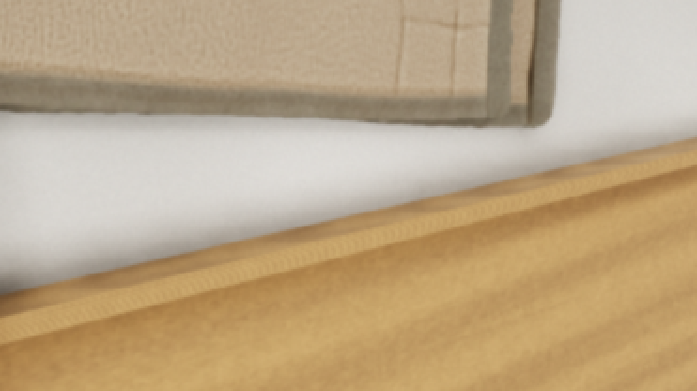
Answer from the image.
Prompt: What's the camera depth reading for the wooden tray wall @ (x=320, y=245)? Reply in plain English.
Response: Seen from the camera, the wooden tray wall @ (x=320, y=245) lies at a depth of 28.7 centimeters.

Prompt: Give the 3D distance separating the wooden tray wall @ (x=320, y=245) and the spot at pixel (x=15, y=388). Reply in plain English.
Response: The distance from the wooden tray wall @ (x=320, y=245) to the spot at pixel (x=15, y=388) is 11.8 centimeters.

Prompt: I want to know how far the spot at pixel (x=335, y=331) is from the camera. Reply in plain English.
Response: The scene depth at the spot at pixel (x=335, y=331) is 31.9 centimeters.

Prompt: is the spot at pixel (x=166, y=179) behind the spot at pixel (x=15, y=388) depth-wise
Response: Yes

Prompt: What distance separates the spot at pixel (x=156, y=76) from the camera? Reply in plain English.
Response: Measured from the camera, the spot at pixel (x=156, y=76) is 25.3 centimeters away.

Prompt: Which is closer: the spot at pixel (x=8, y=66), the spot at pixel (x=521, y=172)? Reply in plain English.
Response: Between the spot at pixel (x=8, y=66) and the spot at pixel (x=521, y=172), the one more in the foreground is the spot at pixel (x=8, y=66).

